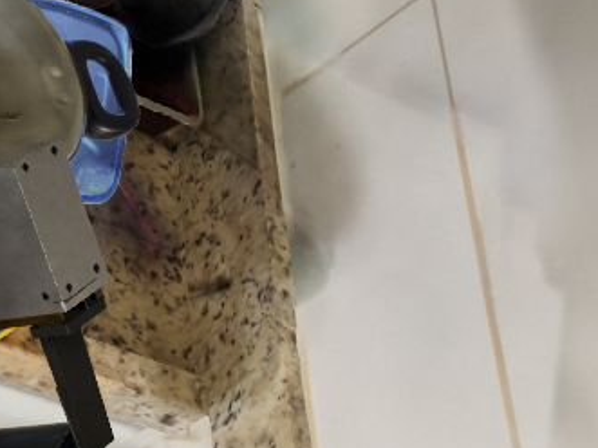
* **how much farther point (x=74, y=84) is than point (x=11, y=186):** 1 ft
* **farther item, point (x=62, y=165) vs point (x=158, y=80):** point (x=158, y=80)
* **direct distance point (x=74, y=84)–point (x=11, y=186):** 1 ft
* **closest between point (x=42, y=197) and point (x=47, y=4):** point (x=42, y=197)
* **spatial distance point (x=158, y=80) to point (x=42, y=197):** 2 ft
